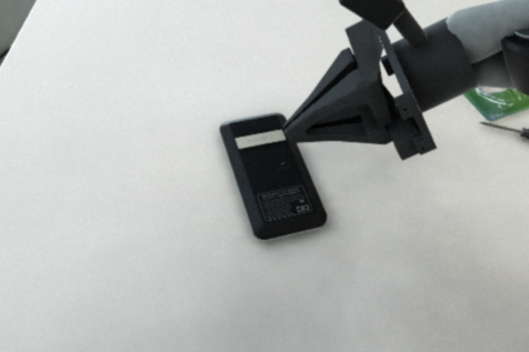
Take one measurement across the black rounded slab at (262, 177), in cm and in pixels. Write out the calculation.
Physical size ≈ 6.0 cm
Opposite edges: (236, 186), (305, 163)
Size in pixels = √((305 - 236)² + (186 - 163)²) = 73 px
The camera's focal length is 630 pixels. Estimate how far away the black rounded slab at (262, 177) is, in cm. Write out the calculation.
Distance from the camera = focal length · physical size / size in pixels = 630 · 6.0 / 73 = 51.8 cm
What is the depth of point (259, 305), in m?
0.437
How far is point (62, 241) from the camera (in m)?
0.458
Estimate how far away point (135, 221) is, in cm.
47.5
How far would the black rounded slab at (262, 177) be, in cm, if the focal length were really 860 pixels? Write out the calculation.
Distance from the camera = focal length · physical size / size in pixels = 860 · 6.0 / 73 = 70.7 cm
